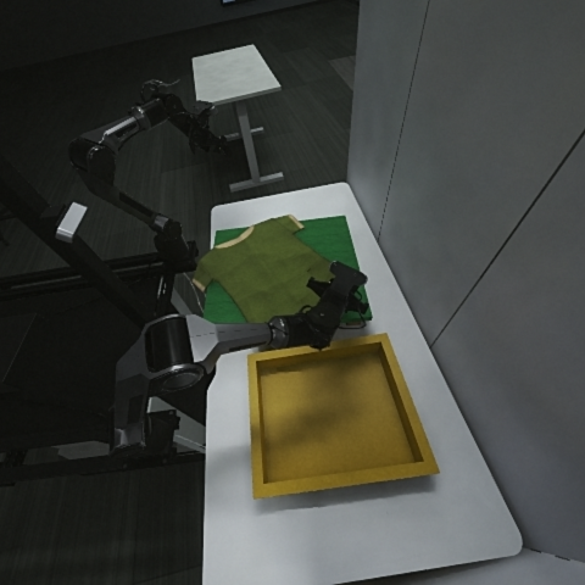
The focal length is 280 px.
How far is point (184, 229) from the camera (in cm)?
235.3
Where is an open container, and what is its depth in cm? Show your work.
Location: (361, 401)
Opposite edges: (250, 425), (412, 403)
Apparent size = √((412 − 250)² + (425 − 403)²) = 163 px
Actual size ≈ 35.9 cm
Distance from the camera = focal length × actual size / apparent size = 280 × 35.9 / 163 = 61.7 cm
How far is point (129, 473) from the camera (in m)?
1.329
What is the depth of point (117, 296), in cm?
69.8
